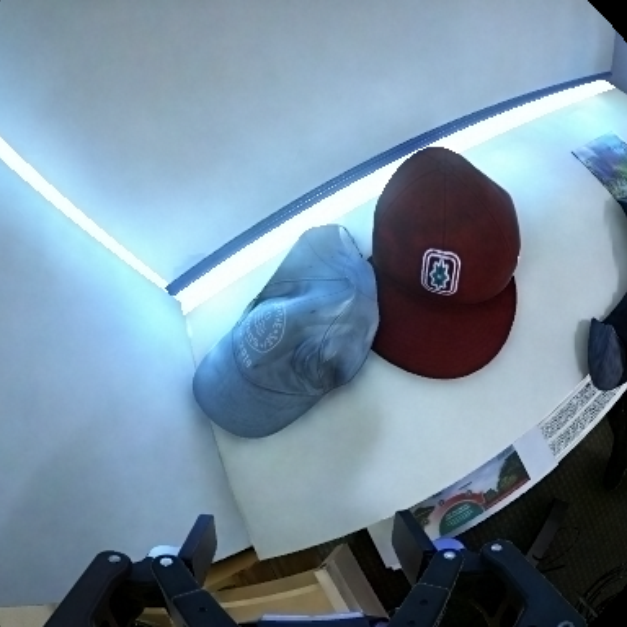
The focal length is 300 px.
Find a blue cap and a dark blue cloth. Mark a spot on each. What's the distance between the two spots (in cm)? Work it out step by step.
Blue cap: pixel (299, 315), depth ≈ 26.7 cm
Dark blue cloth: pixel (621, 333), depth ≈ 16.9 cm
Difference across the image ≈ 33.5 cm
Depth difference = 26.7 - 16.9 = 9.8 cm
Straight-line distance = √(difference across the image² + depth difference²) = √(33.5² + 9.8²) = 34.9 cm
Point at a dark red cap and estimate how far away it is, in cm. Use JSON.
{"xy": [449, 332], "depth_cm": 26.9}
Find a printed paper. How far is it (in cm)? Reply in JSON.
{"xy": [586, 152], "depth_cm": 27.7}
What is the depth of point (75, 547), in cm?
10.6
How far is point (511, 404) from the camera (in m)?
0.225
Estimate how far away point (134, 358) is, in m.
0.280
